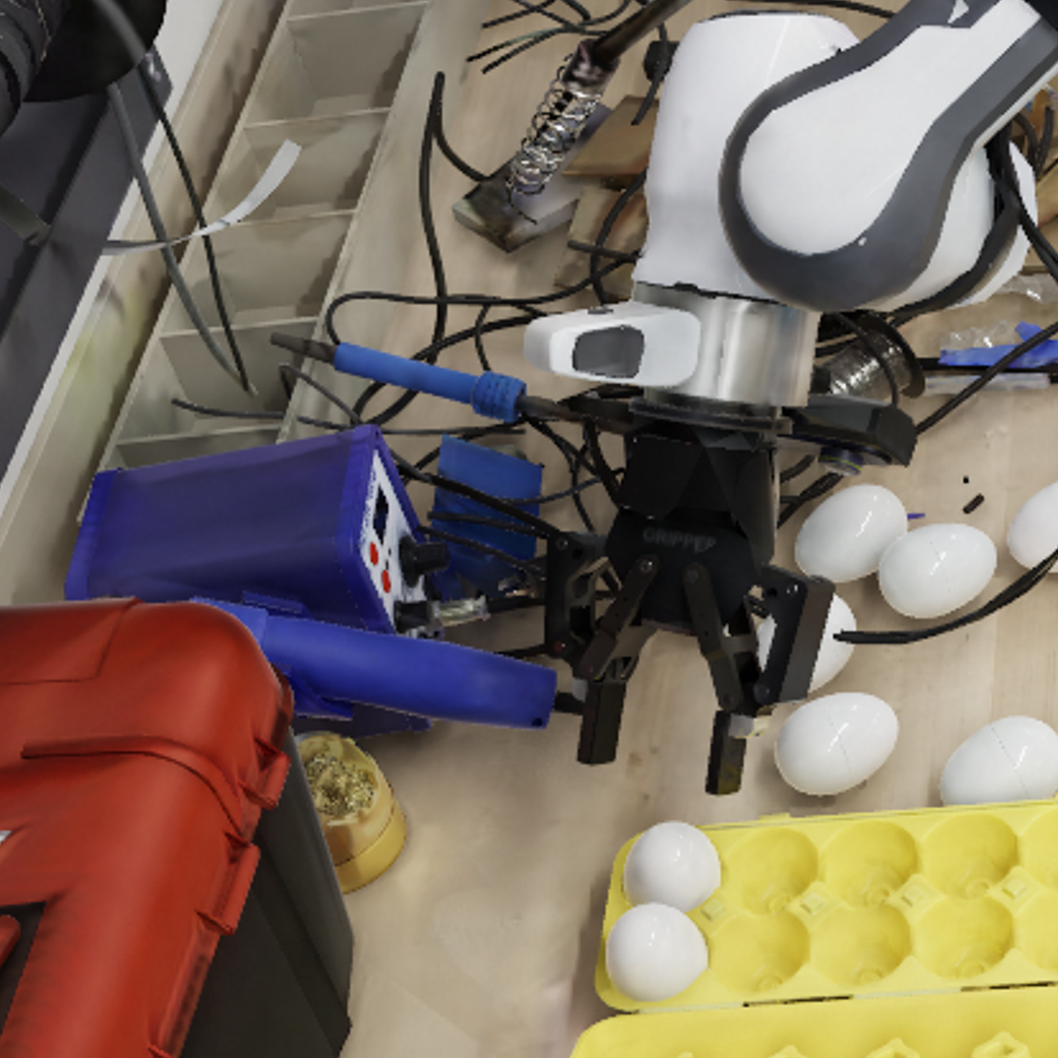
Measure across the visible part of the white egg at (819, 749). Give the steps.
True span ≈ 6.2 cm
Endpoints: (779, 770), (894, 713)
Span in pixels = √((894 − 779)² + (770 − 713)²) = 128 px
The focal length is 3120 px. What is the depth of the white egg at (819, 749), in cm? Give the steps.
Distance = focal length × true span ÷ span in pixels = 3120 × 6.2 ÷ 128 = 151.1 cm
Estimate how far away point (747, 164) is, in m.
1.301
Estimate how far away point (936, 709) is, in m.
1.556
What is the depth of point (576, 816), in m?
1.547
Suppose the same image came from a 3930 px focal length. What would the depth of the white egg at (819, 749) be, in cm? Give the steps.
Distance = focal length × true span ÷ span in pixels = 3930 × 6.2 ÷ 128 = 190.4 cm
